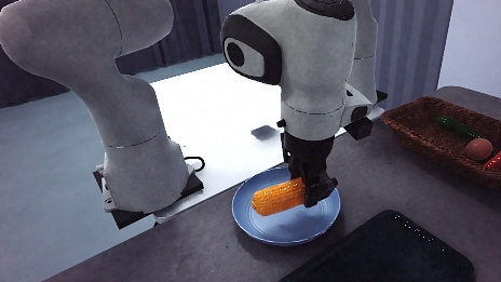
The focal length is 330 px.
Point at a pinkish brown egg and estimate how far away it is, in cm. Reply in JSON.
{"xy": [484, 146], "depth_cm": 66.8}
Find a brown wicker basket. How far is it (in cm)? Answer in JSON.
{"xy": [420, 139], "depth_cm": 68.6}
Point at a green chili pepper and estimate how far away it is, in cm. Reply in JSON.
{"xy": [461, 131], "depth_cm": 75.9}
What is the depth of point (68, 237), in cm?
161.5
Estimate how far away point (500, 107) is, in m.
0.908
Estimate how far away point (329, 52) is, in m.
0.357
